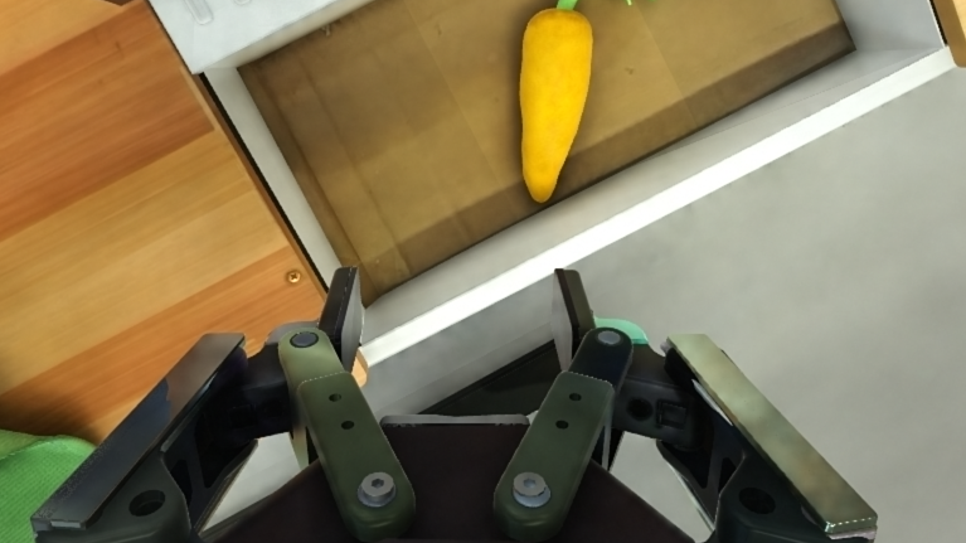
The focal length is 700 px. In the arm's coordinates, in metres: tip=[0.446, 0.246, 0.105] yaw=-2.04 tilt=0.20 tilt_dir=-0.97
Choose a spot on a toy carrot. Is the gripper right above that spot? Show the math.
Toy carrot: pixel (562, 91)
Spot straight below the gripper: (427, 188)
Error right in the image ~ 0.070 m
Error up in the image ~ 0.057 m
Image right, in the arm's axes = (cos(yaw), sin(yaw)) = (cos(-2.04), sin(-2.04)) = (-0.452, -0.892)
Image up, in the arm's axes = (-sin(yaw), cos(yaw)) = (0.892, -0.452)
Move = error right * image right + error up * image up = 0.070 * (-0.452, -0.892) + 0.057 * (0.892, -0.452) = (0.019, -0.088) m
Target = tip + move = (0.446, 0.246) + (0.019, -0.088) = (0.465, 0.158) m
Distance to move = sqrt(0.019**2 + (-0.088)**2) = 0.090 m
Lined up (within 0.02 m)? 0.090 >= 0.02, so no
